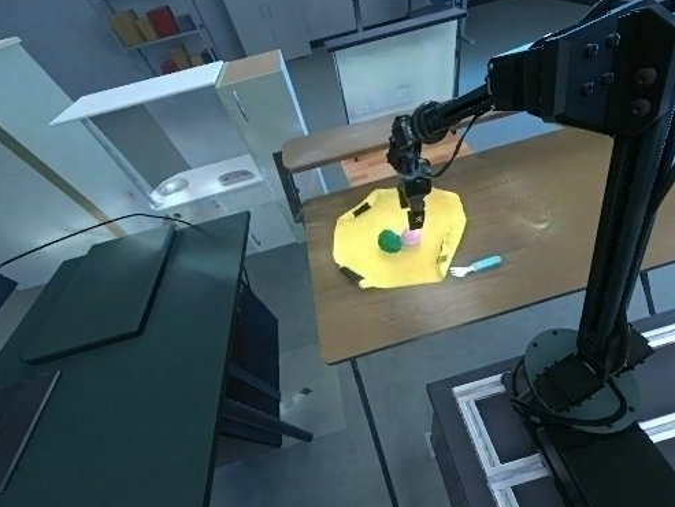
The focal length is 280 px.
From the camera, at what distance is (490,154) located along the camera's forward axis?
2.286ft

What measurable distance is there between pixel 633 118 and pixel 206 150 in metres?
1.70

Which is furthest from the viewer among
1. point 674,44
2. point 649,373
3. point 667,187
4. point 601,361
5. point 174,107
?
point 174,107

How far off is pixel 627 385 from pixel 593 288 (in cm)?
14.9

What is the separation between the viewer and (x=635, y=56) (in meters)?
0.11

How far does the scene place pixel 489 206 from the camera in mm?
587

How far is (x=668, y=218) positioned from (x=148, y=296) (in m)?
1.16

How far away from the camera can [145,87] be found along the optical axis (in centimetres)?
120.2

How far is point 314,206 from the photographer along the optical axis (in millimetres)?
735

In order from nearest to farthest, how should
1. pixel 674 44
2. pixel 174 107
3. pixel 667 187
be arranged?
pixel 674 44 → pixel 667 187 → pixel 174 107

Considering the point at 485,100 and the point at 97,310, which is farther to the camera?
the point at 97,310

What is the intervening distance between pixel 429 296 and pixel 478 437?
0.724 feet

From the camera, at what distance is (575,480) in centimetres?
23.9

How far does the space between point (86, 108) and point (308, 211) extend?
1059 mm

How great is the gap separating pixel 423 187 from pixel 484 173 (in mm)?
322

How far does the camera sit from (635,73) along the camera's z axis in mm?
112

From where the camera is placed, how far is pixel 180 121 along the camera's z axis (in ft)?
4.64

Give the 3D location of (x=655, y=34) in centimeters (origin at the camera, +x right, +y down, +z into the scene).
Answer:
(13.8, -9.4, 10.1)

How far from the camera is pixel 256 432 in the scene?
755mm

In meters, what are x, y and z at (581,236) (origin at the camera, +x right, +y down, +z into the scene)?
(0.479, -0.034, 0.483)

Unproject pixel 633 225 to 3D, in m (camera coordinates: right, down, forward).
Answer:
(0.177, -0.017, 0.143)

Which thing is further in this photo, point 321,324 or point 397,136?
point 321,324

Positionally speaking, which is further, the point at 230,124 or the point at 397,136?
the point at 230,124
